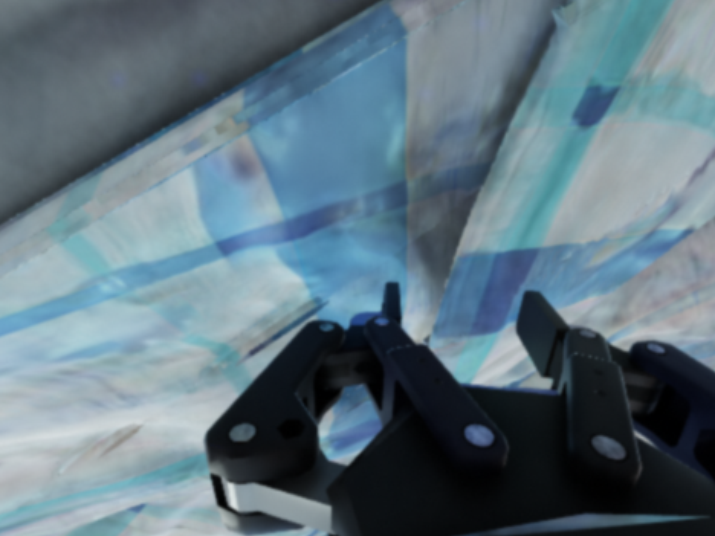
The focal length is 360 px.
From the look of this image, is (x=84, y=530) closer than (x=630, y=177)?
No

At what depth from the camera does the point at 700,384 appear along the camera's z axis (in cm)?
9.3

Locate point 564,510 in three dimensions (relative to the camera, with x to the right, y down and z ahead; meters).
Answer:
(0.038, 0.044, 0.061)

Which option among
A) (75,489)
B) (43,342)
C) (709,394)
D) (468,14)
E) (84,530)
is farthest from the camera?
(84,530)

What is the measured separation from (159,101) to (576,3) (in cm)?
13.4

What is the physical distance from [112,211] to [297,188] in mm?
56

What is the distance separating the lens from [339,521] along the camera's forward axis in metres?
0.06

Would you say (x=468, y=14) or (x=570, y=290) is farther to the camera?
(x=570, y=290)

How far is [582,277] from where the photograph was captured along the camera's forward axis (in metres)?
0.20

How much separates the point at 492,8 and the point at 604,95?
50 mm

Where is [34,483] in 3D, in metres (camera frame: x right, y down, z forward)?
(-0.172, 0.116, 0.191)

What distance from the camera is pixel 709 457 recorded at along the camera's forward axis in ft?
0.30

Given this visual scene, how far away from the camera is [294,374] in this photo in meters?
0.10

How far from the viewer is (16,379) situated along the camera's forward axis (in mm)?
144

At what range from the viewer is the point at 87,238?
11.6 centimetres

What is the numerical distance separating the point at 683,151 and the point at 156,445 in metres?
0.31

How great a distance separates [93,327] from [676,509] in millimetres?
179

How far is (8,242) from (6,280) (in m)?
0.01

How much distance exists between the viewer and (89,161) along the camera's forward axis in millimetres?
134

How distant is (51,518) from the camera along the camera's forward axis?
0.21 metres

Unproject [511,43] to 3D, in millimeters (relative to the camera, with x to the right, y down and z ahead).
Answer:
(51, -73, 122)

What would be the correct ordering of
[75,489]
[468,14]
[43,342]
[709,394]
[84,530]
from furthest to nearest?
[84,530], [75,489], [43,342], [468,14], [709,394]

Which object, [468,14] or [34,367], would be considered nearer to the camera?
[468,14]
